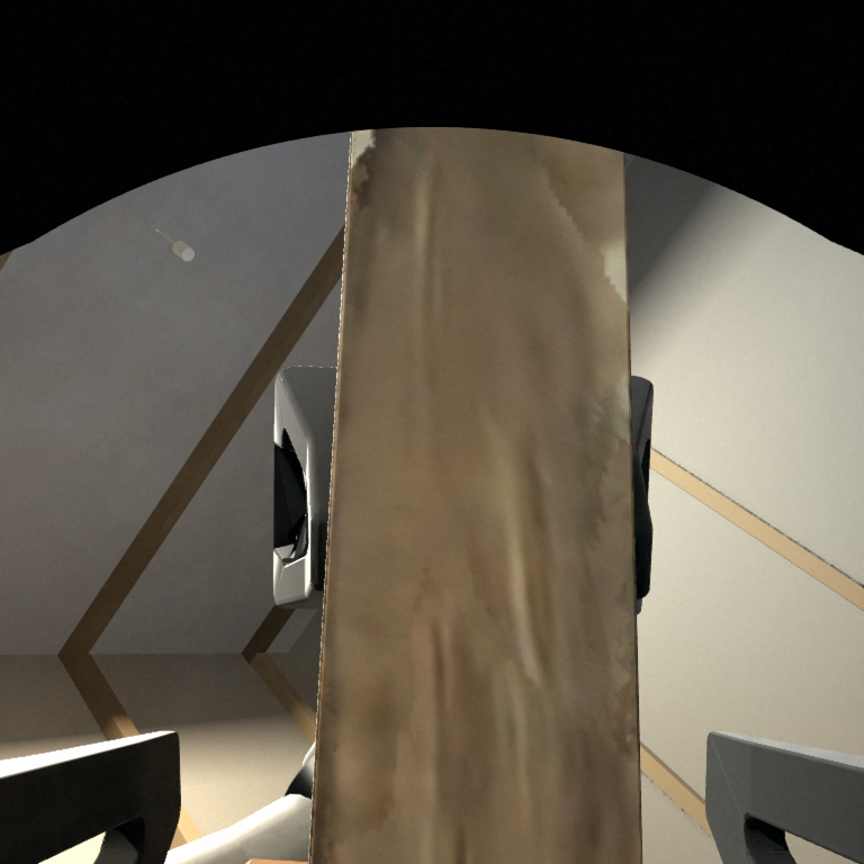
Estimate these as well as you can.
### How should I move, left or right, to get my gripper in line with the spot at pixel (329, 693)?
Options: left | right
left

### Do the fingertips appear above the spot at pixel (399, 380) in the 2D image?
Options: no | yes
no

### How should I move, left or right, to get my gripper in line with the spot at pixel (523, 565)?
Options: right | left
right

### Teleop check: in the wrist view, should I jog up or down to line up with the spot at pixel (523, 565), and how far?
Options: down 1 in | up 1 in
up 1 in

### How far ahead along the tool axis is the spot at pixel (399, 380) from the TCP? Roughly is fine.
1 in

